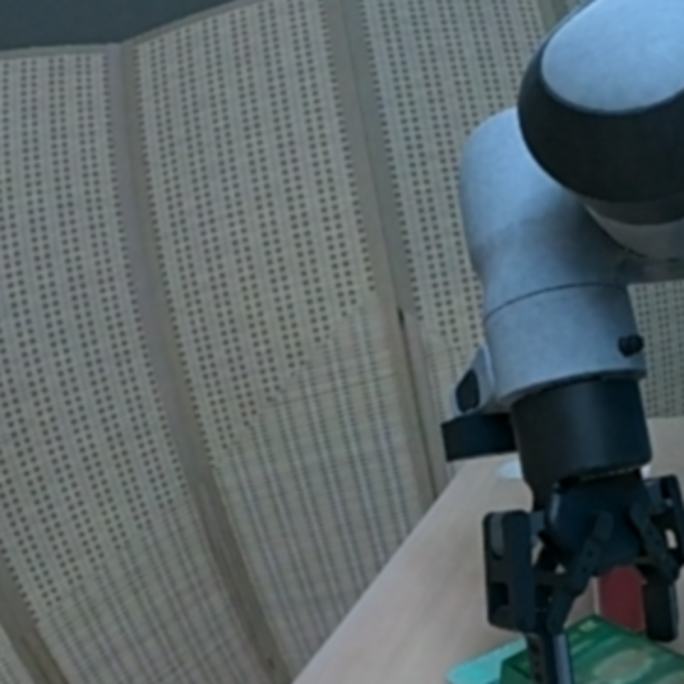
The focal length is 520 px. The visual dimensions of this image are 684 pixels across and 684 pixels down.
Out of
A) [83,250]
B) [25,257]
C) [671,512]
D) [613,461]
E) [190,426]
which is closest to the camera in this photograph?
[613,461]

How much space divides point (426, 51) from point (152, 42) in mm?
594

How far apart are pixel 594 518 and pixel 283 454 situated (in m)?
0.888

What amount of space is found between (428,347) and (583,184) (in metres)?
0.847

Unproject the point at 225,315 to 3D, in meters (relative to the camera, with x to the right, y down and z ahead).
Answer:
(-0.236, -0.057, 1.050)

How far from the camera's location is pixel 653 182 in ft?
0.523

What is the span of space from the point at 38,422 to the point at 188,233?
18.48 inches

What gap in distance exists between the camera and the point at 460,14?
38.23 inches

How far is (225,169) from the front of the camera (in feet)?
3.347

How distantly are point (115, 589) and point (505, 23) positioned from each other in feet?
4.725

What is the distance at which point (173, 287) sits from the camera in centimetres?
105.7

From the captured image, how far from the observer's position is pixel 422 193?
39.28 inches

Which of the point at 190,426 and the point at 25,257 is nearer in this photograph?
the point at 25,257

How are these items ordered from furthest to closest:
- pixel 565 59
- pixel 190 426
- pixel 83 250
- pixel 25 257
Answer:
pixel 190 426 > pixel 83 250 > pixel 25 257 > pixel 565 59

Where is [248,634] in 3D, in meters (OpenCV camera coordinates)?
(-0.251, 0.681, 1.103)

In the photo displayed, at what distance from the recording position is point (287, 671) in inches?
44.45

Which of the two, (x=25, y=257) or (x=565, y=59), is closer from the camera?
(x=565, y=59)

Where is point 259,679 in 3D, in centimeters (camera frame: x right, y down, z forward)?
(-24.1, 81.8, 110.2)

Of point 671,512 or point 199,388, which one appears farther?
point 199,388

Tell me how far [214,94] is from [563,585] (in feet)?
3.573

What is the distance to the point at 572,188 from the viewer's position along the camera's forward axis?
7.37 inches

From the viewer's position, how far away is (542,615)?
0.210 metres

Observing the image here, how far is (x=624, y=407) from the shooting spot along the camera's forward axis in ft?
0.754
